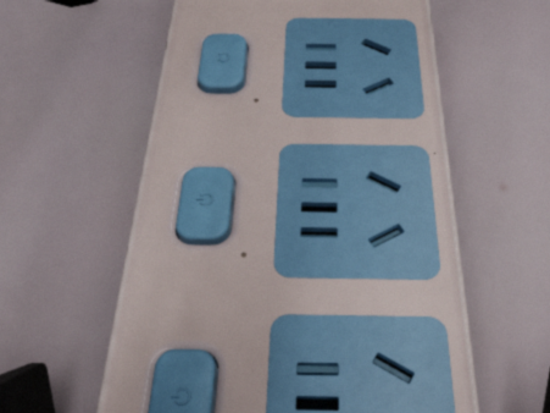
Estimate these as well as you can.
I can touch the spot at (501,275) with my fingertips by moving 5.1 centimeters right, 0.6 centimeters up and 3.9 centimeters forward.
